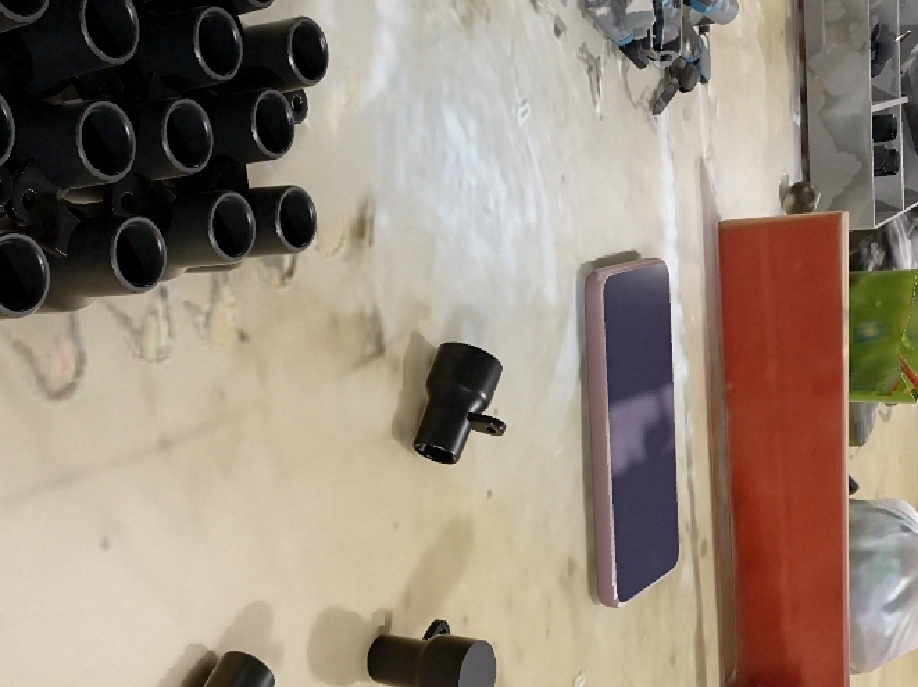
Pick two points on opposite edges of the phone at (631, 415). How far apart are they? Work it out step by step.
Actual span ≈ 16.7 cm
Opposite edges: (626, 262), (637, 595)
Apparent span = √((637 − 626)² + (595 − 262)²) = 333 px
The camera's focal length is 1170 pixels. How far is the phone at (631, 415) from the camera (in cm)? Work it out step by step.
Depth = focal length × actual span ÷ apparent span = 1170 × 16.7 ÷ 333 = 58.7 cm
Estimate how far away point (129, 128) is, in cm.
26.9
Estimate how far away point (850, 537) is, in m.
0.766
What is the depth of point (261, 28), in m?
0.319
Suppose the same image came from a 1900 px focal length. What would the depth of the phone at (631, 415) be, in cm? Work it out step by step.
Depth = focal length × actual span ÷ apparent span = 1900 × 16.7 ÷ 333 = 95.3 cm
